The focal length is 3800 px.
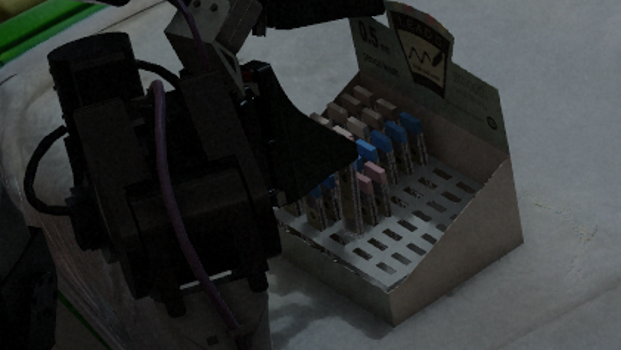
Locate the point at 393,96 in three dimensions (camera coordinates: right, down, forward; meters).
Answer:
(0.060, -0.057, 2.777)

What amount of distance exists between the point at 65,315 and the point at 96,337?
0.099 m

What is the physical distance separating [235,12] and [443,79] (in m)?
0.215

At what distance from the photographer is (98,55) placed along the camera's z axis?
2.503 metres

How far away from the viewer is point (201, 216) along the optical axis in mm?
2214

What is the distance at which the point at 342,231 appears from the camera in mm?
2719

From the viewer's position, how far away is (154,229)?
2.210 meters

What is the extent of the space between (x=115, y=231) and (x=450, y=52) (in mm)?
513

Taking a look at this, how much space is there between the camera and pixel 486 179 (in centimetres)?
272.9

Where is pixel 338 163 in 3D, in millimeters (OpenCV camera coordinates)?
(20, -8, 2648)

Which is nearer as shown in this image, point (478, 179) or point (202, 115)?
point (202, 115)

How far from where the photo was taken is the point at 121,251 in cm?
223.2

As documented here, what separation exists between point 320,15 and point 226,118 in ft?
1.603

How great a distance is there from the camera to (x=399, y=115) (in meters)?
2.784

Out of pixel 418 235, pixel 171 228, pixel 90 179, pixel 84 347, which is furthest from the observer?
pixel 84 347

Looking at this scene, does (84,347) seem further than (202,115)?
Yes

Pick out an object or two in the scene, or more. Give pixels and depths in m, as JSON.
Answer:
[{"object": "clear case", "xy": [354, 216], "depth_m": 2.677}, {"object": "cardboard display tray", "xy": [393, 61], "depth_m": 2.751}]

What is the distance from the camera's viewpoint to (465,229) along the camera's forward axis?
8.808 ft
